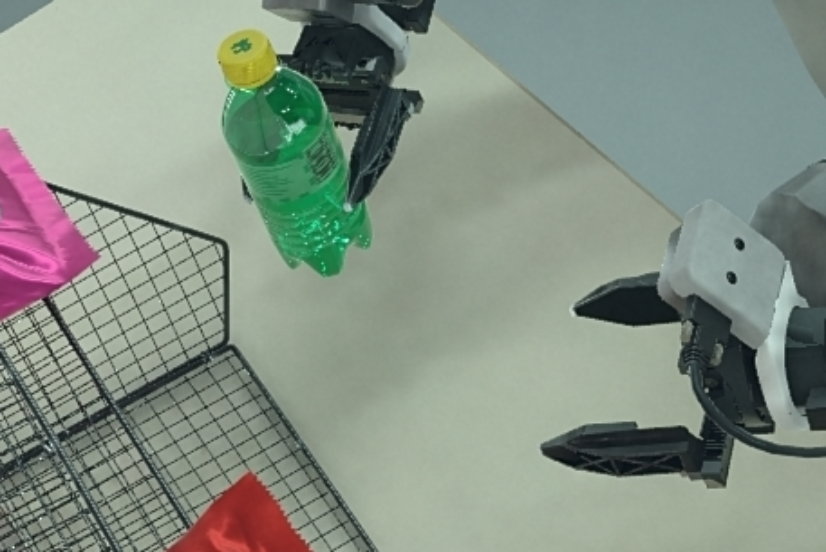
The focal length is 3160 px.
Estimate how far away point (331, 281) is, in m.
1.824
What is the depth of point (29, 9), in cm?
329.8
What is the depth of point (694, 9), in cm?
305.6
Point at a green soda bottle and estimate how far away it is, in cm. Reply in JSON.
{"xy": [293, 143], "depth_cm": 171.4}
